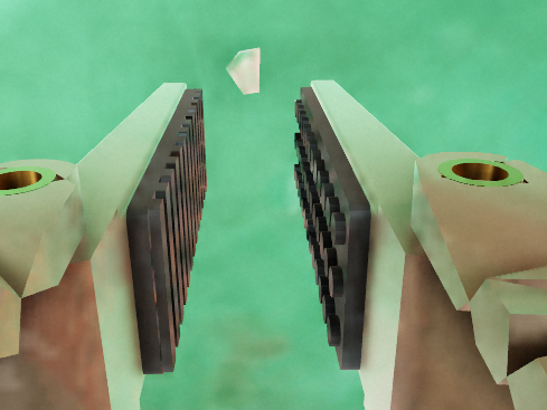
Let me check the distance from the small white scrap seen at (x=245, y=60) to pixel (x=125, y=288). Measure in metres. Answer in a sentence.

The real-world distance between the small white scrap seen at (x=245, y=60) and pixel (x=125, y=288) is approximately 0.090 m.

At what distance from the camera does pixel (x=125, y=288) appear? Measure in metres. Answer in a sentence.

The distance from the camera to pixel (x=125, y=288) is 0.051 m.

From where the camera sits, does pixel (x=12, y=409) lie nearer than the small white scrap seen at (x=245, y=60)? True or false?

true

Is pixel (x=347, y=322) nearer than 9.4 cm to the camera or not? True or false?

true

